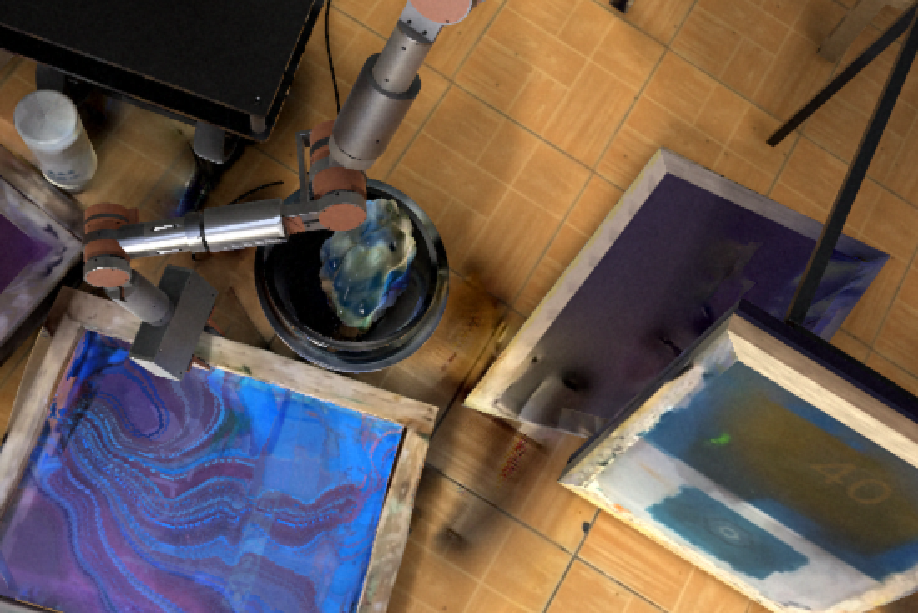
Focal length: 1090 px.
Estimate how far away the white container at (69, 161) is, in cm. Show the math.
Real span ~ 8.4 cm
Edge pixels: (40, 167), (93, 148)
Span in the image = sqrt((93 - 40)**2 + (167 - 148)**2) = 56 px
Distance = focal length * real span / span in the image = 1090 * 8.4 / 56 = 163.5 cm
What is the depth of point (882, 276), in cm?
209.5
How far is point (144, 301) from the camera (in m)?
1.458
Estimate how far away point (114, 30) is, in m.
1.495
